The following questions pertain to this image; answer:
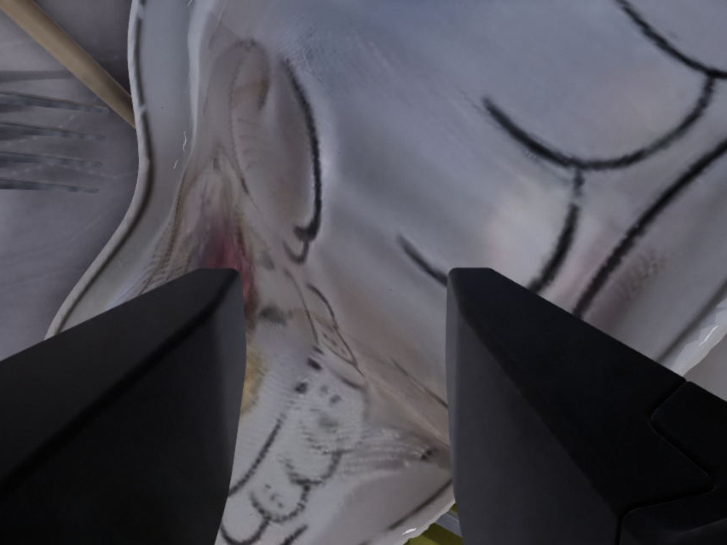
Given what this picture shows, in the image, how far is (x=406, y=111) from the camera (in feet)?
0.499

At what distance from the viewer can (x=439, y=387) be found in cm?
15.6

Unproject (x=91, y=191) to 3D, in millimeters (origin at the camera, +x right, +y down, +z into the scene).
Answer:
(-63, -19, 234)

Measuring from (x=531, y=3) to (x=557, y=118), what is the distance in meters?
0.022

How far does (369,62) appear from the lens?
0.158 m

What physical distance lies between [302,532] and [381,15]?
0.312 feet

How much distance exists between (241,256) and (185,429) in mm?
126

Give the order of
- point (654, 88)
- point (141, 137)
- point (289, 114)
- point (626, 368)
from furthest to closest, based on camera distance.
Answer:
1. point (141, 137)
2. point (289, 114)
3. point (654, 88)
4. point (626, 368)

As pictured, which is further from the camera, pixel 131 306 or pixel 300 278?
pixel 300 278

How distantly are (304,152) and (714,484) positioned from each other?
12.4 centimetres

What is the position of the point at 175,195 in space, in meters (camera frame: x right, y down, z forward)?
(-0.043, -0.018, 0.235)

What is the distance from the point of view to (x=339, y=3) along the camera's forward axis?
0.545 feet

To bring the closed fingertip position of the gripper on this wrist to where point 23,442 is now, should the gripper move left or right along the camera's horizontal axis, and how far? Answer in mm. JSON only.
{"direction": "left", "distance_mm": 16}

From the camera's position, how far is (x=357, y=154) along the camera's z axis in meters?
0.158

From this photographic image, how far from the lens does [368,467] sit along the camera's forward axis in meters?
0.191

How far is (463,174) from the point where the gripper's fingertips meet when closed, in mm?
53

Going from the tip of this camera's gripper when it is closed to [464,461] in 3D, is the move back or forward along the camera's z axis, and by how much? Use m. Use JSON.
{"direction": "back", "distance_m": 0.017}

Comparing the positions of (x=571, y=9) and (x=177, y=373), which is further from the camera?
(x=571, y=9)

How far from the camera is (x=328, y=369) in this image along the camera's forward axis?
0.629 feet

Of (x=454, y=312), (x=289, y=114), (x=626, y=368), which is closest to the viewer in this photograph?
(x=626, y=368)

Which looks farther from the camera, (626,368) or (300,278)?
(300,278)

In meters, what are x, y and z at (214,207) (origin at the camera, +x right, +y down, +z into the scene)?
(-0.031, -0.013, 0.209)

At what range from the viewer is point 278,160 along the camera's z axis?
17.1cm

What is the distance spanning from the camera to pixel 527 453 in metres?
0.061

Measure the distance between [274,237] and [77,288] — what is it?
0.271 ft

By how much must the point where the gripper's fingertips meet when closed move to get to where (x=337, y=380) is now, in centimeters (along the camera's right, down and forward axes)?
(-0.3, 1.6, 9.4)
